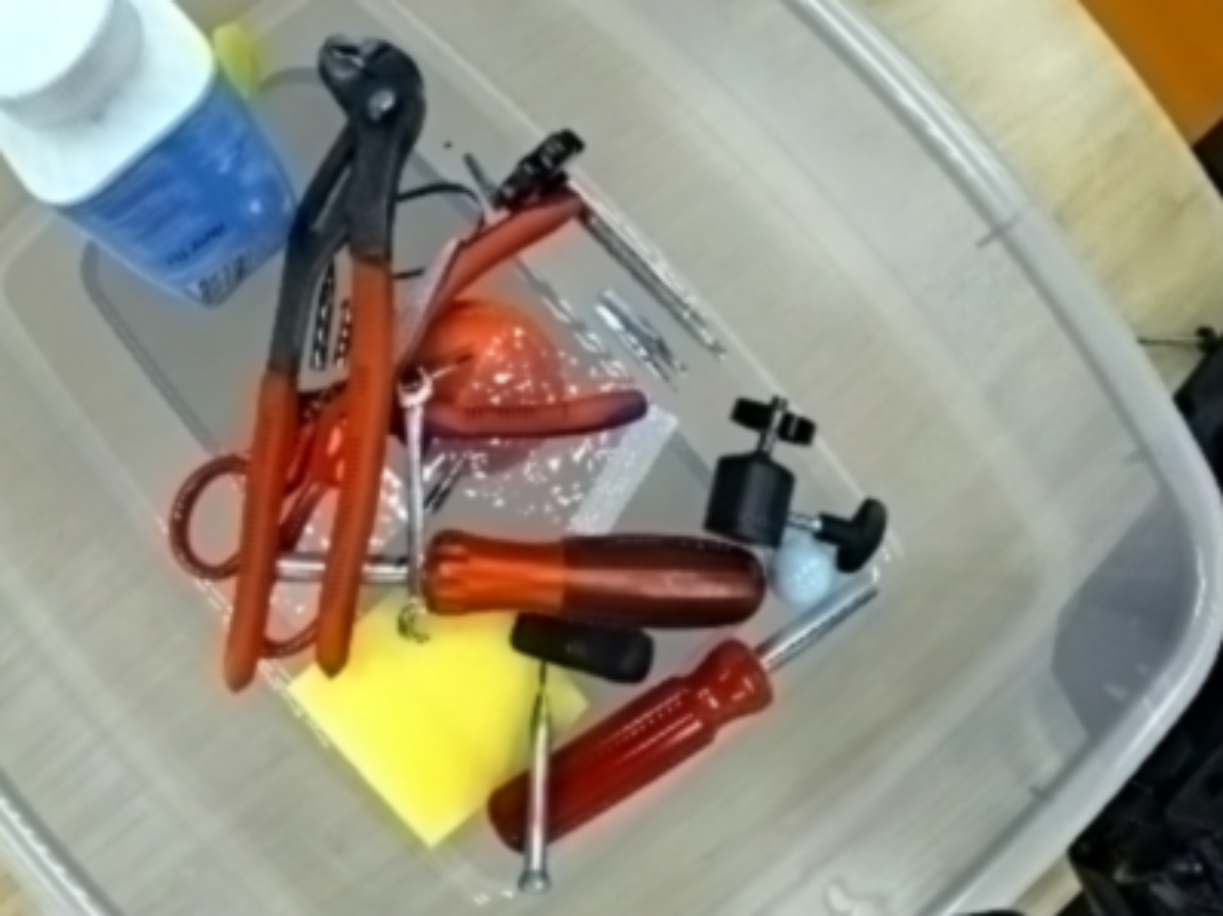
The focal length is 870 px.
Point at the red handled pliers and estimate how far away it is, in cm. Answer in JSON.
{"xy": [384, 105], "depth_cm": 27.4}
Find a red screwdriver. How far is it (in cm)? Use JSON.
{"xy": [620, 758], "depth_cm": 27.6}
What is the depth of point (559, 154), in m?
0.264
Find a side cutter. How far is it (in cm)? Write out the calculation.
Pixel: (547, 421)
Edge pixels: (423, 424), (646, 410)
Span in the image = √((646 - 423)² + (424 - 410)²) = 223 px
Real span ≈ 7.2 cm
Depth = focal length × real span / span in the image = 870 × 7.2 / 223 = 28.1 cm
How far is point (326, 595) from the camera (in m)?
0.262
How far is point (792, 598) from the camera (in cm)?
28.2
